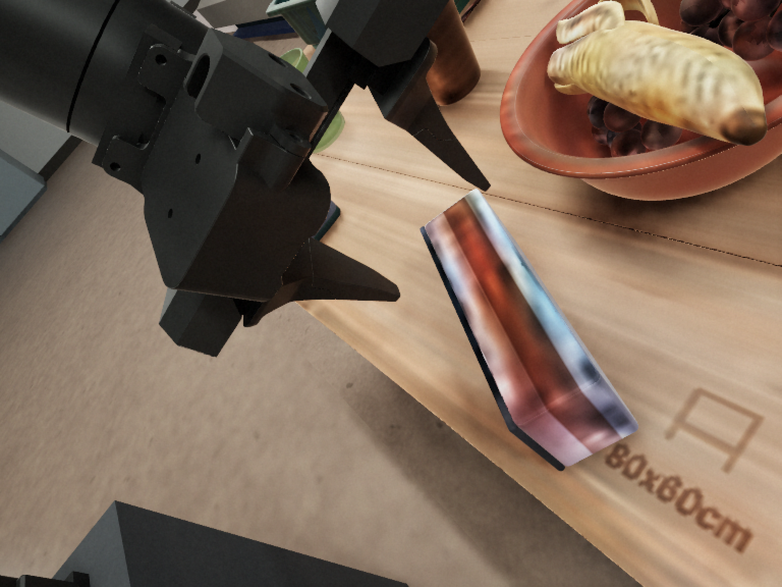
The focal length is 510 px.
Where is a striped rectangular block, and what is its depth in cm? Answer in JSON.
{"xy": [516, 314], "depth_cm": 22.1}
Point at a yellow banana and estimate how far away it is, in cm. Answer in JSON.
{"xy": [706, 70], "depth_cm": 18.1}
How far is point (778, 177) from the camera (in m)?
0.240
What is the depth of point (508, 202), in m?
0.340
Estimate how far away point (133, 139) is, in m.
0.171
